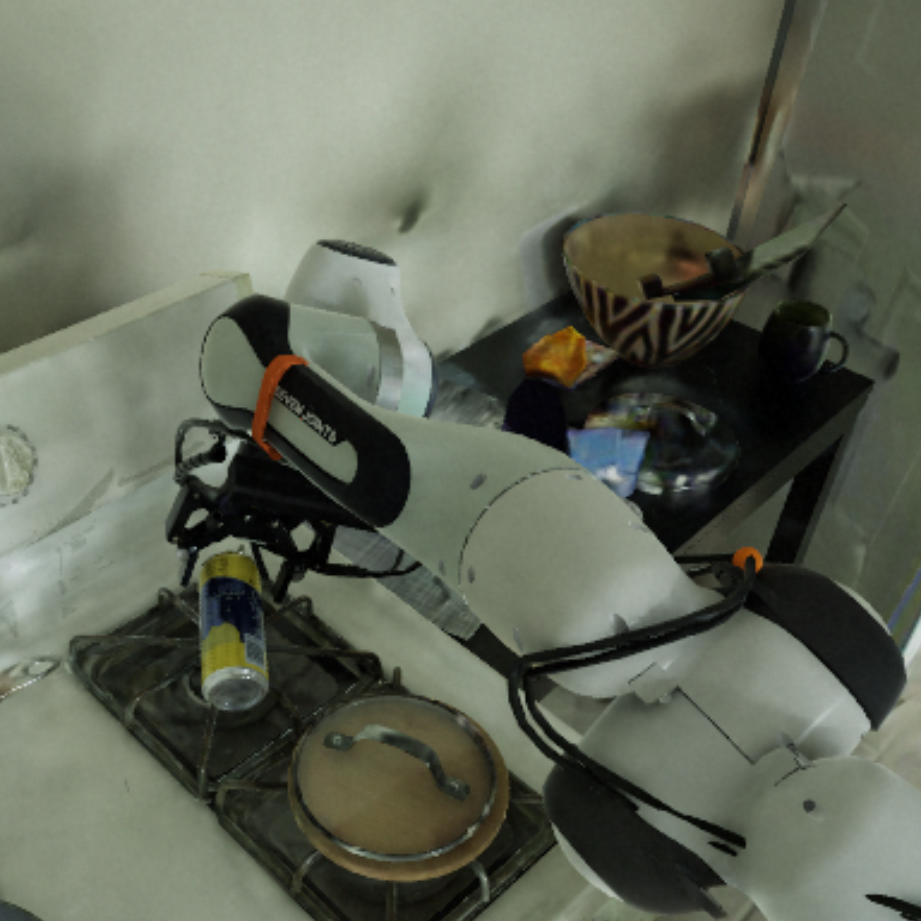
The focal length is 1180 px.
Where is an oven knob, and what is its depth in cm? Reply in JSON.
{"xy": [5, 449], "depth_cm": 97.5}
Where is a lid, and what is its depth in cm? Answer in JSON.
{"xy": [392, 754], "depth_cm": 96.2}
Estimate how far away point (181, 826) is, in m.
0.978
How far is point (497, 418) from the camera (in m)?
1.717
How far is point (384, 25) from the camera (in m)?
1.408
